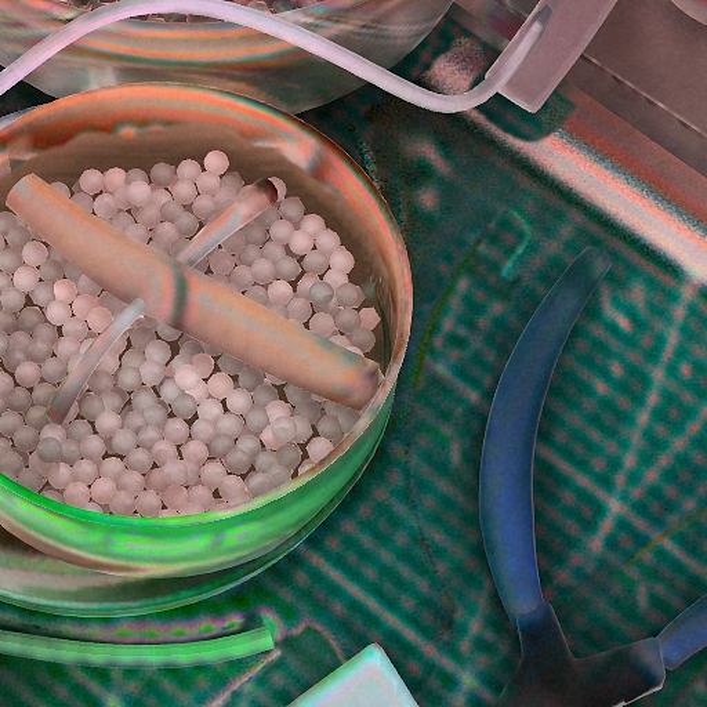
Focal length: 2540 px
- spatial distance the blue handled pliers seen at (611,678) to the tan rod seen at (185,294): 116mm
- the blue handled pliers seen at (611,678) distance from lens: 507mm
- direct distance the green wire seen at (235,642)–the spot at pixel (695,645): 93mm
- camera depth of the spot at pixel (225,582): 512mm
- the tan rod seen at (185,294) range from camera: 520mm
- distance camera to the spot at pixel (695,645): 512mm
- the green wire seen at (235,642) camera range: 514mm
